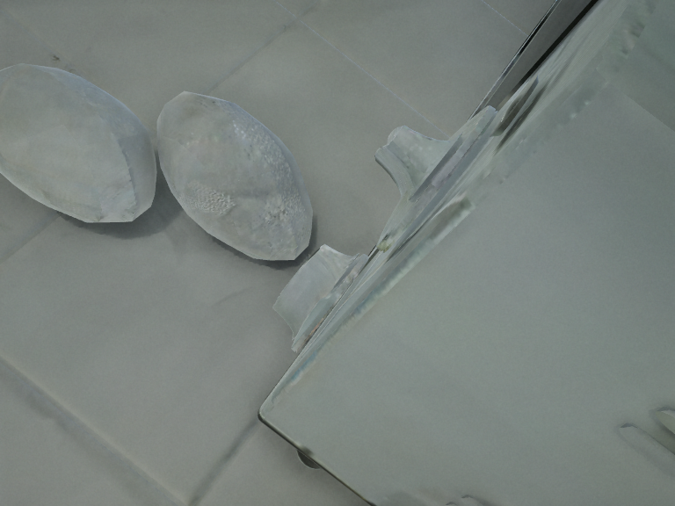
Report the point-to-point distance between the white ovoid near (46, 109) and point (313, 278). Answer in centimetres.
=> ~9.6 cm.
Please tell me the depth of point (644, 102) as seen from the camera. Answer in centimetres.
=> ~8.7 cm.
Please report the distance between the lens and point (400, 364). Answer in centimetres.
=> ~15.8 cm.
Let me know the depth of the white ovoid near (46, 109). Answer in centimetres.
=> ~20.8 cm.
